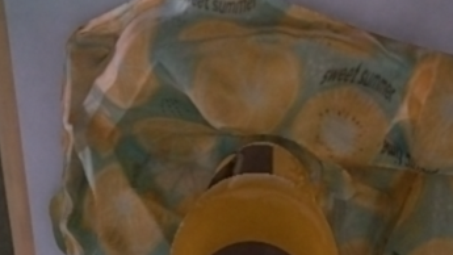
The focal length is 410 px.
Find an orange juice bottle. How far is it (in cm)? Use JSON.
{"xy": [237, 210], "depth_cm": 13.2}
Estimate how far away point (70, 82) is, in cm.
20.2
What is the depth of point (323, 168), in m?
0.207
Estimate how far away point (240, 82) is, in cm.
16.4
